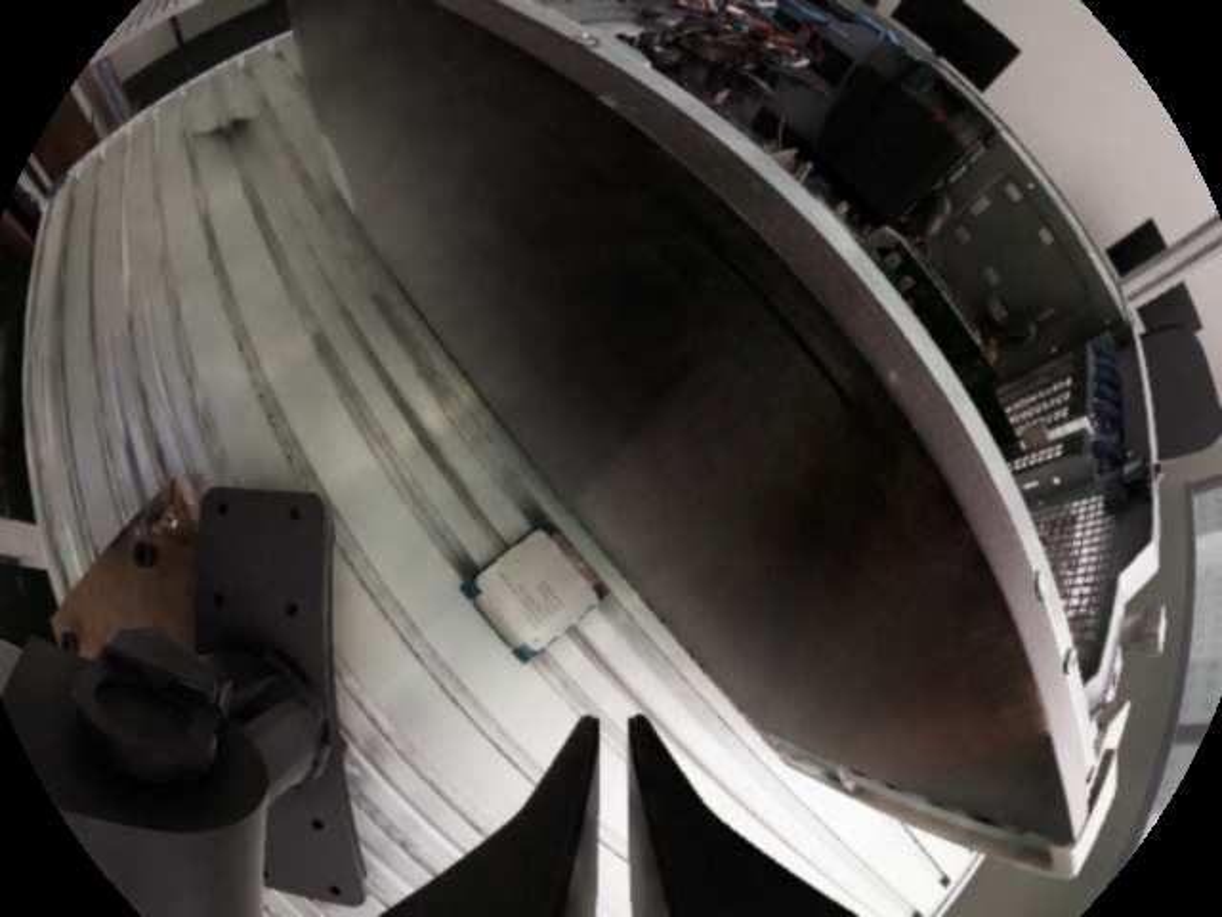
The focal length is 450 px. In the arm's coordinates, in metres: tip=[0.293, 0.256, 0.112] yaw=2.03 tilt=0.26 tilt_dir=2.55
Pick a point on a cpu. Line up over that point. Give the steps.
Cpu: pixel (531, 575)
Where the gripper would land: (544, 644)
Error right in the image ~ -0.006 m
Error up in the image ~ 0.031 m
Image right, in the arm's axes = (cos(yaw), sin(yaw)) = (cos(2.03), sin(2.03)) = (-0.443, 0.896)
Image up, in the arm's axes = (-sin(yaw), cos(yaw)) = (-0.896, -0.443)
Move = error right * image right + error up * image up = -0.006 * (-0.443, 0.896) + 0.031 * (-0.896, -0.443) = (-0.025, -0.019) m
Target = tip + move = (0.293, 0.256) + (-0.025, -0.019) = (0.268, 0.237) m
Length of the move = sqrt((-0.025)**2 + (-0.019)**2) = 0.031 m
Lined up before the move (within 0.02 m)? 0.031 >= 0.02, so no
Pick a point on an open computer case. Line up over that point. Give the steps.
Open computer case: pixel (610, 333)
Where the gripper would land: (544, 644)
Error right in the image ~ 0.000 m
Error up in the image ~ 0.075 m
Image right, in the arm's axes = (cos(yaw), sin(yaw)) = (cos(2.03), sin(2.03)) = (-0.443, 0.896)
Image up, in the arm's axes = (-sin(yaw), cos(yaw)) = (-0.896, -0.443)
Move = error right * image right + error up * image up = 0.000 * (-0.443, 0.896) + 0.075 * (-0.896, -0.443) = (-0.067, -0.033) m
Target = tip + move = (0.293, 0.256) + (-0.067, -0.033) = (0.226, 0.223) m
Length of the move = sqrt((-0.067)**2 + (-0.033)**2) = 0.075 m
Lined up before the move (within 0.02 m)? 0.075 >= 0.02, so no
